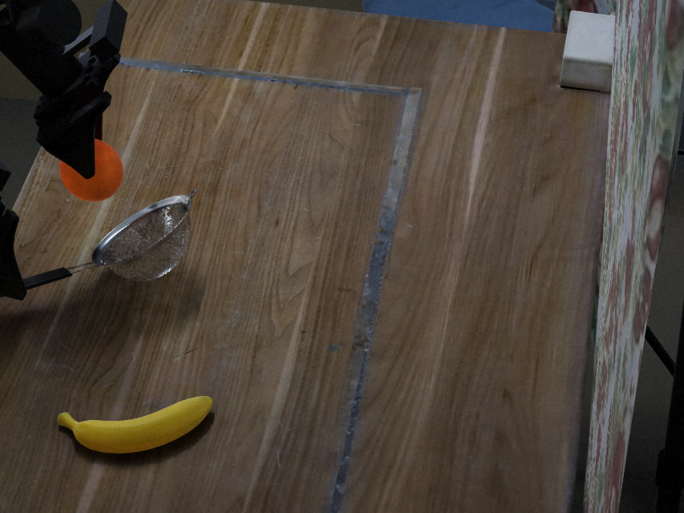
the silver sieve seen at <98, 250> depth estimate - 3.16 meters
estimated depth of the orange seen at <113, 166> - 3.08 meters
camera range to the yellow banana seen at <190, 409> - 2.91 meters
